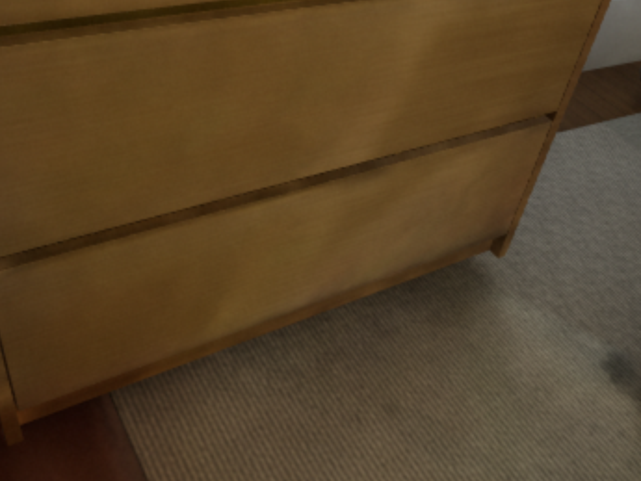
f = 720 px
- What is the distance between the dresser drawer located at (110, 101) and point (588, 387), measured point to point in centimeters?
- roughly 81.3 centimeters
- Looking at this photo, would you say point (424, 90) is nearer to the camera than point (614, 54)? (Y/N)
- Y
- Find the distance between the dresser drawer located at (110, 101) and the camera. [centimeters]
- roughly 62.8 centimeters
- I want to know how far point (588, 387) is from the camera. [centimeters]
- roughly 108.0 centimeters
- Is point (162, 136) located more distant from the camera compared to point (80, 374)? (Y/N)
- N
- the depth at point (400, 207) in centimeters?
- roughly 96.1 centimeters
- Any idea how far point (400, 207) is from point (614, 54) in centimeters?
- roughly 127.2 centimeters
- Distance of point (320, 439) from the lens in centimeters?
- roughly 94.7 centimeters
